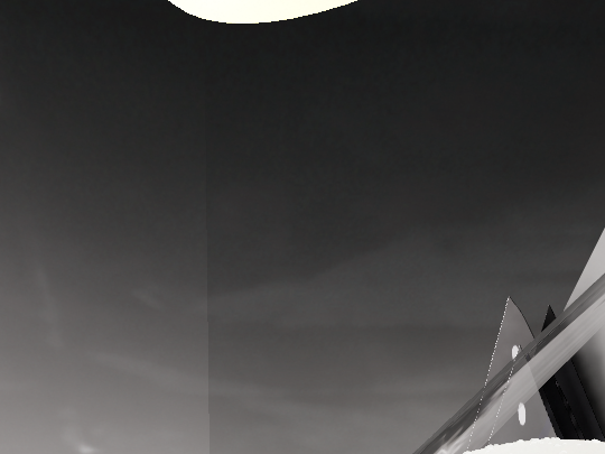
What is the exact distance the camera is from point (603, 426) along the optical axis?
0.419m

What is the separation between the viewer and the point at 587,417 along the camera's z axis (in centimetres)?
42.6

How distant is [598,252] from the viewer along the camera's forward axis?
0.420 meters

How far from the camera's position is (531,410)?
422 millimetres

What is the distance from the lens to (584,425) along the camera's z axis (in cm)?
42.8

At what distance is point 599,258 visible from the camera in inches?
16.50

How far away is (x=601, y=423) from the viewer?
0.421 metres
